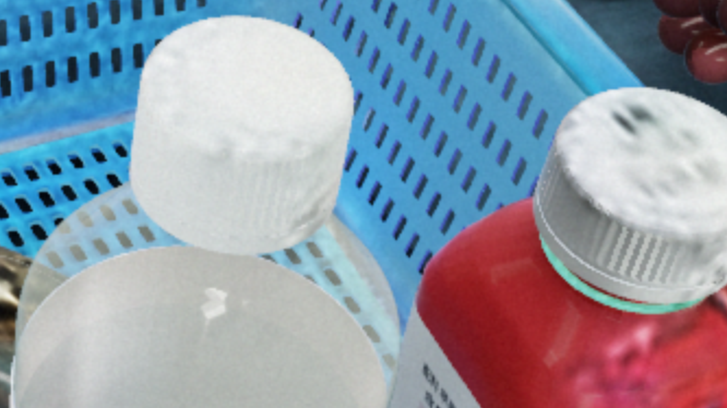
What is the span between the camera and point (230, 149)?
0.26 metres

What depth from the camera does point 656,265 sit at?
0.33 m

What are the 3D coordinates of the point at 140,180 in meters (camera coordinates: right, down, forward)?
(-0.033, -0.004, 0.278)

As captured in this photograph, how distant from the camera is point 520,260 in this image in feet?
1.16

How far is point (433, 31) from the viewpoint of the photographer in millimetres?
531

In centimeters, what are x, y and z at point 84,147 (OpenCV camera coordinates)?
(-8.6, -1.8, 57.7)

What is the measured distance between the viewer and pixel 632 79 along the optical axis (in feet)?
1.59

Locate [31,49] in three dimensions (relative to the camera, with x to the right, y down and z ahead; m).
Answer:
(-0.101, -0.047, 0.569)

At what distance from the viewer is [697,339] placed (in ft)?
1.14

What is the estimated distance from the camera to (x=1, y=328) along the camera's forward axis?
1.585ft

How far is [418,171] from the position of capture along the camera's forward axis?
1.791 ft

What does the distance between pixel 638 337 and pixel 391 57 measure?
8.65 inches

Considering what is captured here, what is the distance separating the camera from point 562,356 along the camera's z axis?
344 mm
